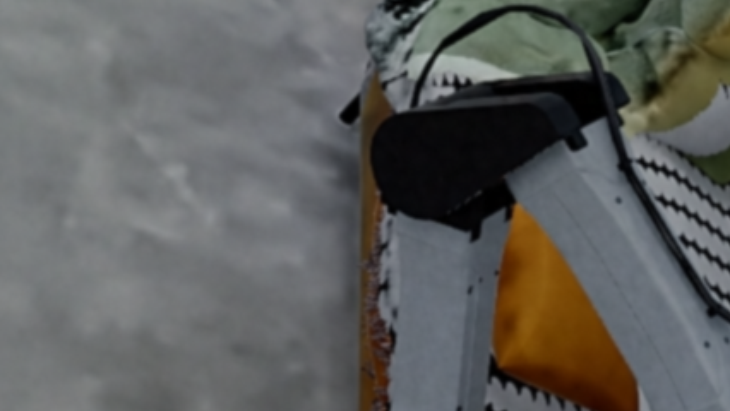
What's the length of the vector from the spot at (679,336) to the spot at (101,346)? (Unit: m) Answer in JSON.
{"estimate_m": 0.94}
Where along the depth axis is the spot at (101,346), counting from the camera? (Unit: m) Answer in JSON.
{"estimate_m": 1.35}
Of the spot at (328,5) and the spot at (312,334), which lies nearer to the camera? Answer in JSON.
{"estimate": "spot at (312,334)"}
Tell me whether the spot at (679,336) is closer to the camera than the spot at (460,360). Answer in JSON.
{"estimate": true}
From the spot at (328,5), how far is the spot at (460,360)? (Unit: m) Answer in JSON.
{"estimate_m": 1.50}
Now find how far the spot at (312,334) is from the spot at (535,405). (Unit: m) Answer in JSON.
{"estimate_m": 0.52}
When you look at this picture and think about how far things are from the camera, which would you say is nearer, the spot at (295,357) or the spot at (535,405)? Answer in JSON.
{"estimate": "spot at (535,405)"}
